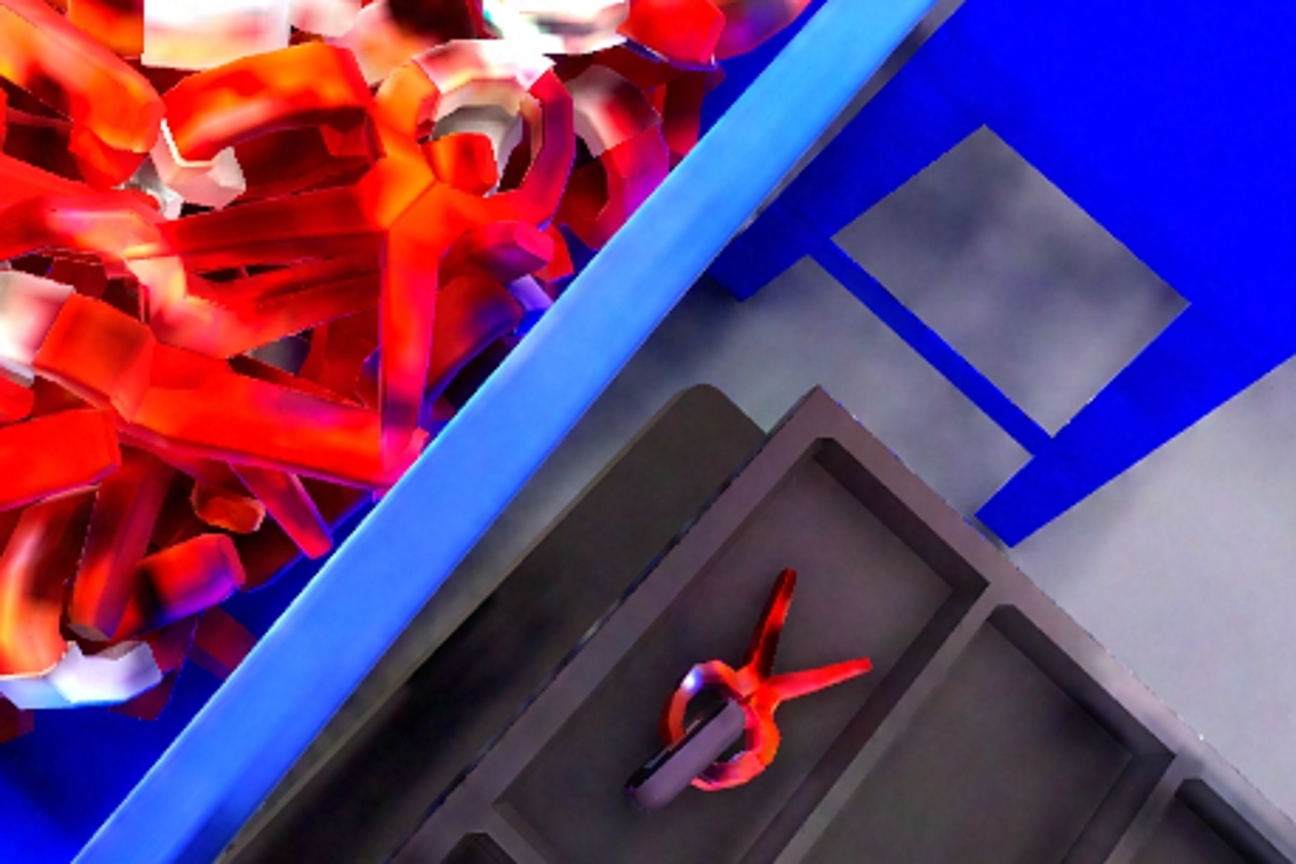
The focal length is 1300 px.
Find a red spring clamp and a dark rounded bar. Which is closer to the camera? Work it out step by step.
Red spring clamp: at (207, 309), depth ≈ 21.4 cm
Dark rounded bar: at (718, 724), depth ≈ 45.2 cm
Depths: 21.4 < 45.2
Closer: red spring clamp
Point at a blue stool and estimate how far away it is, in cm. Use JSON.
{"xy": [1147, 57], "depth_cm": 75.3}
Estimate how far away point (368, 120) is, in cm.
22.3
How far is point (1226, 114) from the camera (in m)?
0.750
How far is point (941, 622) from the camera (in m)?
0.509
